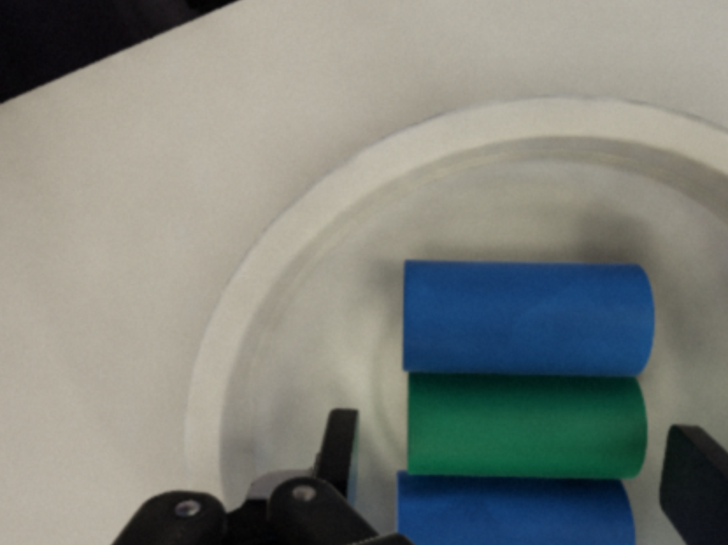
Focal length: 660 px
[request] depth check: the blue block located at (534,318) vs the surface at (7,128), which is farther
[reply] surface at (7,128)
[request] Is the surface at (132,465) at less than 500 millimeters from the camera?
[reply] yes
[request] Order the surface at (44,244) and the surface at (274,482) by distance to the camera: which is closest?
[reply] surface at (274,482)
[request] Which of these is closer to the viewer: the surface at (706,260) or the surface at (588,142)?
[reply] surface at (588,142)
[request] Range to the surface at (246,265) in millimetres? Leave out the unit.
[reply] 133
